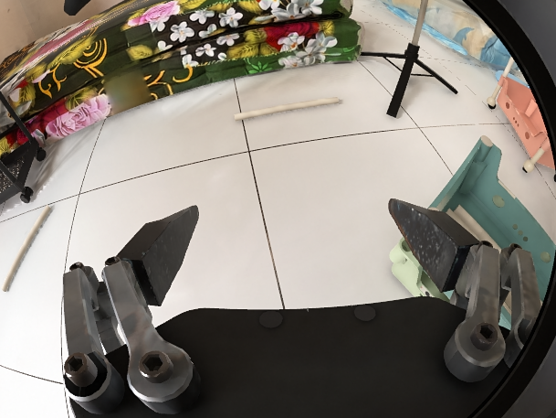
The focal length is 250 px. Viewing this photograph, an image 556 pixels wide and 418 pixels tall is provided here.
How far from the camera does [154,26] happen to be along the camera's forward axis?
43.0 cm

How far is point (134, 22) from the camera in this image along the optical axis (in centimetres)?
40.8

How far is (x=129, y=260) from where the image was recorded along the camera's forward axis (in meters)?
0.07

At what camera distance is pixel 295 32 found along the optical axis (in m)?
0.56

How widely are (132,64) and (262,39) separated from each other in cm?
34.6

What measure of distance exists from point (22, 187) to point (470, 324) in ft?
2.62

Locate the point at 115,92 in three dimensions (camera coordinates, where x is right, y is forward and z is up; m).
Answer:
(-0.435, 0.520, 0.310)

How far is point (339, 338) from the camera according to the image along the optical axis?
4.1 cm

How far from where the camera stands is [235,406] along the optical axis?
0.03 metres

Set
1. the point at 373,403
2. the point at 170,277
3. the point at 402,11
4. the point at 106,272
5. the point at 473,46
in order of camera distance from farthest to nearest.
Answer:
the point at 402,11, the point at 473,46, the point at 170,277, the point at 106,272, the point at 373,403

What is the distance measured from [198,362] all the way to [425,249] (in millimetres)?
91

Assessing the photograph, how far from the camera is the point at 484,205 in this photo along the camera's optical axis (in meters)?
0.32

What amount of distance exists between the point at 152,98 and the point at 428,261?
2.367ft

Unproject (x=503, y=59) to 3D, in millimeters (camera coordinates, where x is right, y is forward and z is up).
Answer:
(1132, 720, 733)

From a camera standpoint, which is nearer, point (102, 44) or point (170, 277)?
point (170, 277)

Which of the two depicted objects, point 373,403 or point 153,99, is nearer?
point 373,403

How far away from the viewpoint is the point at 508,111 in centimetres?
49.5
